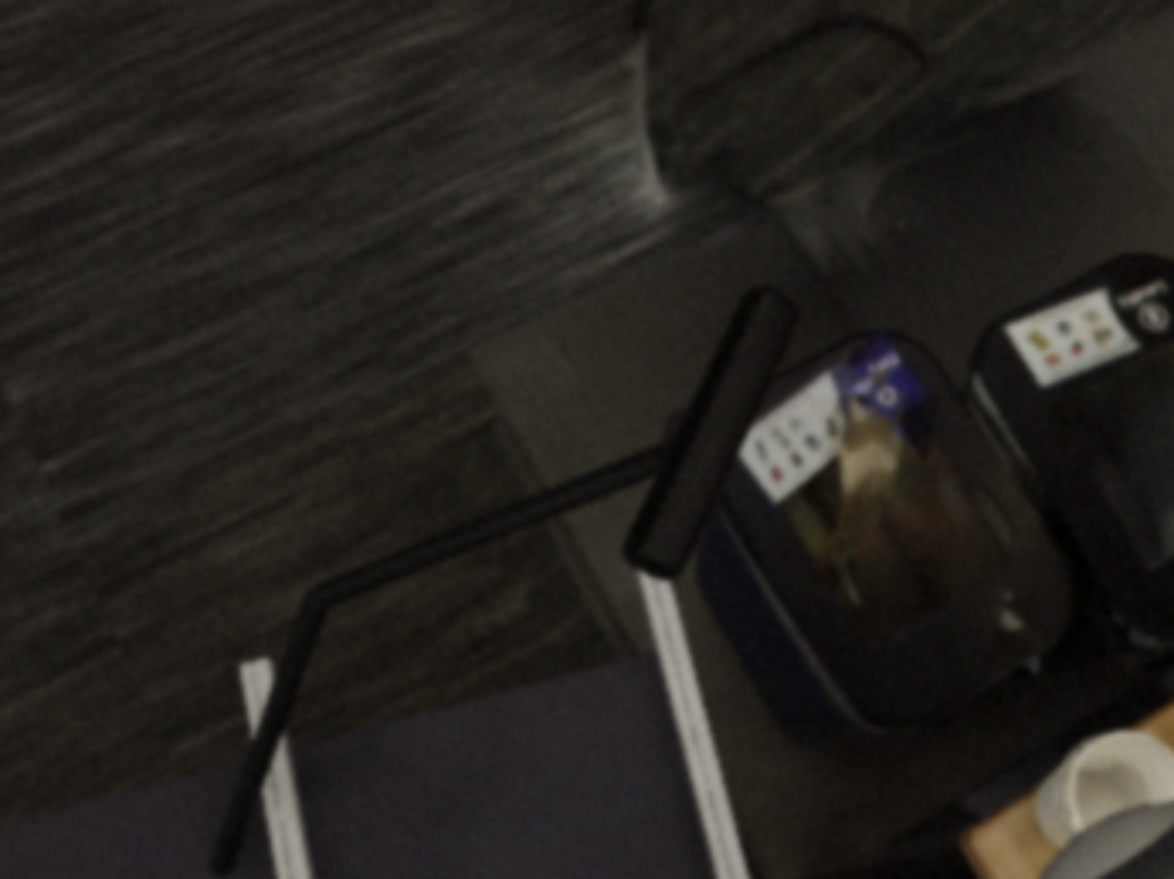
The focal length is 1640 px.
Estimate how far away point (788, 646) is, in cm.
172.4
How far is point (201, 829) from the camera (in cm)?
118.0
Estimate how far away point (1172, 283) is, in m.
1.775
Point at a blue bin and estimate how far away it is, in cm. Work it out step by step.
Location: (965, 626)
Opposite edges: (789, 367), (982, 688)
Apparent size = √((982 − 789)² + (688 − 367)²) = 375 px
True size ≈ 37.6 cm
Distance = focal length × true size / apparent size = 1640 × 37.6 / 375 = 164.4 cm
